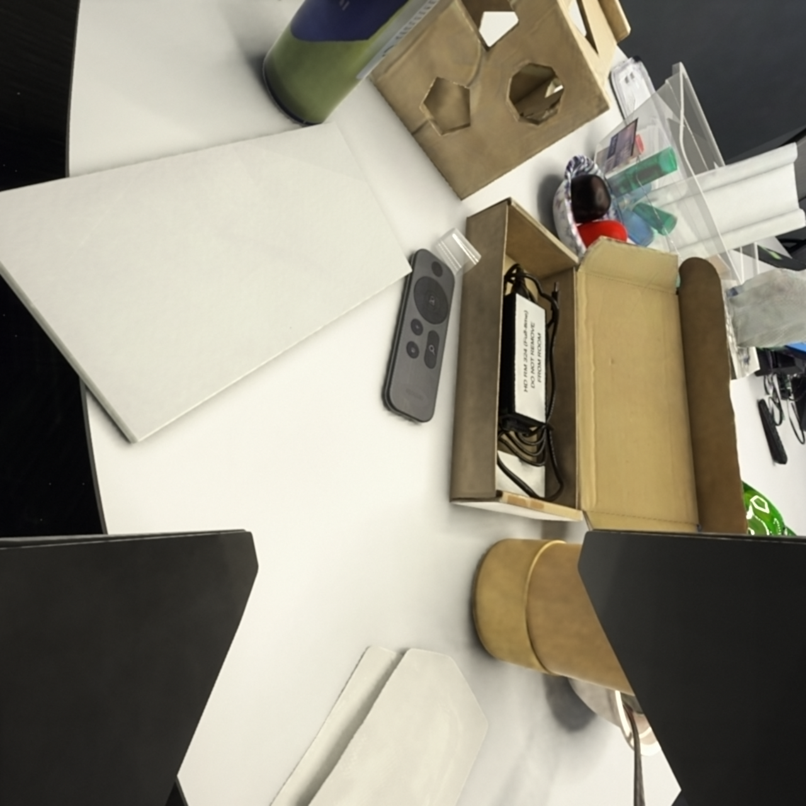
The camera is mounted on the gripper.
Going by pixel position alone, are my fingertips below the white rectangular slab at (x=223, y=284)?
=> Yes
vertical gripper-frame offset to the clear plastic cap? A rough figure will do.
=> Up: 1cm
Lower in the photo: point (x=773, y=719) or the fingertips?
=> Point (x=773, y=719)
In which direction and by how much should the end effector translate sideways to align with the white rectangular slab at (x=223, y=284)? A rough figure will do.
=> Left: 10cm
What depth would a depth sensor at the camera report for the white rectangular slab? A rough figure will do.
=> 25cm
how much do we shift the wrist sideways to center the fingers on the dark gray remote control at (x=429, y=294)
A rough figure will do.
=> Right: 2cm
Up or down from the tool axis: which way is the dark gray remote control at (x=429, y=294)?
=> Down
